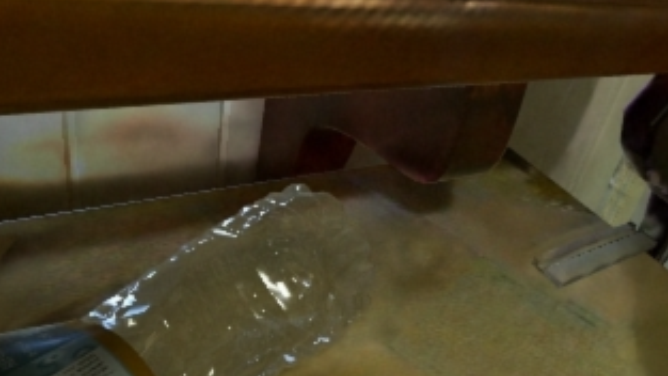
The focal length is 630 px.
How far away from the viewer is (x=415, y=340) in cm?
27.8

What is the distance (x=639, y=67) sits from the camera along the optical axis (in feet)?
0.875

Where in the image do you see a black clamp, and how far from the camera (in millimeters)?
[656, 112], 282 millimeters

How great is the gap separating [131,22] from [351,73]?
0.063 meters

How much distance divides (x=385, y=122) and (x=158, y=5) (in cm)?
15.7

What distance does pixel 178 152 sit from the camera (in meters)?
0.400

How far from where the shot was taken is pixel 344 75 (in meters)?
0.190

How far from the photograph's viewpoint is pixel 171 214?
329 mm

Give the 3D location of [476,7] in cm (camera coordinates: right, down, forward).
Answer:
(4.7, -5.8, 20.1)

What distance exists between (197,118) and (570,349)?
0.815ft

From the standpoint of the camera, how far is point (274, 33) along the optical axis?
17.2 cm

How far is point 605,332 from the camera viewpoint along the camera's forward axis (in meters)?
0.301

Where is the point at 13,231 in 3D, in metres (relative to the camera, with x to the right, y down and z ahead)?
(-0.135, 0.020, 0.302)

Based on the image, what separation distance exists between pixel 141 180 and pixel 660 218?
31.5 cm

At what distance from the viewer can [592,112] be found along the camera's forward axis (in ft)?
1.986

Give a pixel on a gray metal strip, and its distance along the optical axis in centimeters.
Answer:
(568, 263), 33.5 centimeters
